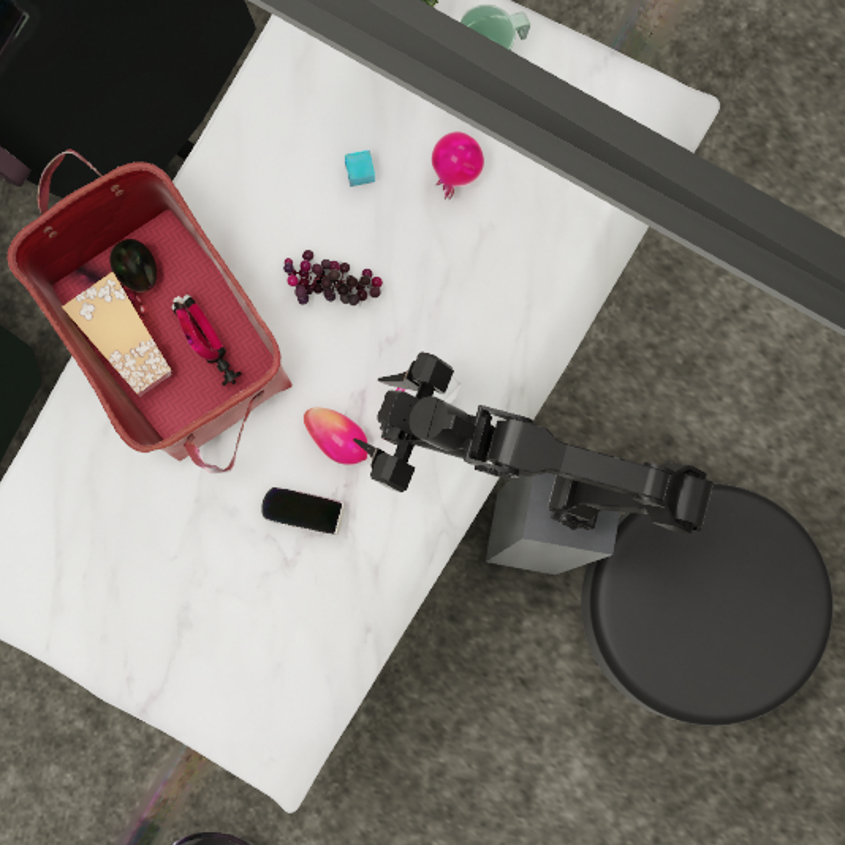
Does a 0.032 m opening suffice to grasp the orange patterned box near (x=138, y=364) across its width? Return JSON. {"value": false}
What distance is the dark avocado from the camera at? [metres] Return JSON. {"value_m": 2.43}
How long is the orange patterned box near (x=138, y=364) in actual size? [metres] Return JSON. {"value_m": 0.18}
